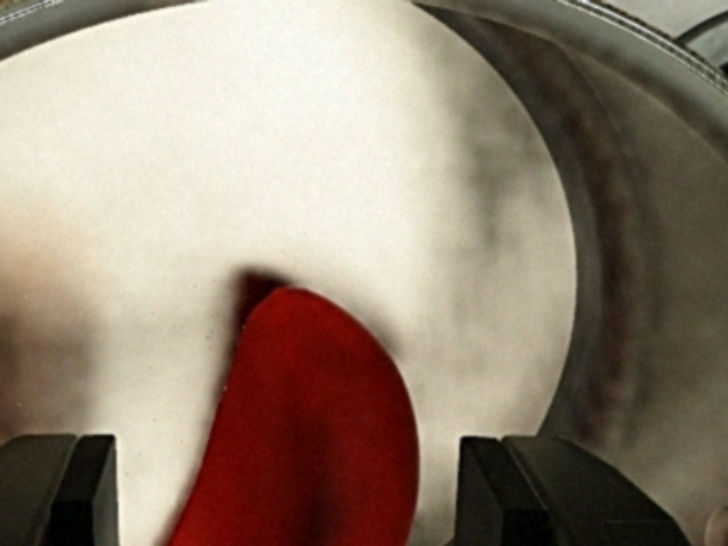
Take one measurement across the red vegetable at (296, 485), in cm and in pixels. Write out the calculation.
Physical size ≈ 2.9 cm
Edge pixels: (204, 453), (411, 527)
Size in pixels = sqrt((411 - 204)^2 + (527 - 453)^2) = 220 px
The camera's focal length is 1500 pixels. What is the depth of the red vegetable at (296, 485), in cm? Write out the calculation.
Distance = focal length * physical size / size in pixels = 1500 * 2.9 / 220 = 19.8 cm
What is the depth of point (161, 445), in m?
0.20
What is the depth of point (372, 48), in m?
0.18
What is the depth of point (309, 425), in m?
0.19
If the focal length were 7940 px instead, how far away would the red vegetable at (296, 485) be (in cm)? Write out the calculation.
Distance = focal length * physical size / size in pixels = 7940 * 2.9 / 220 = 104.7 cm
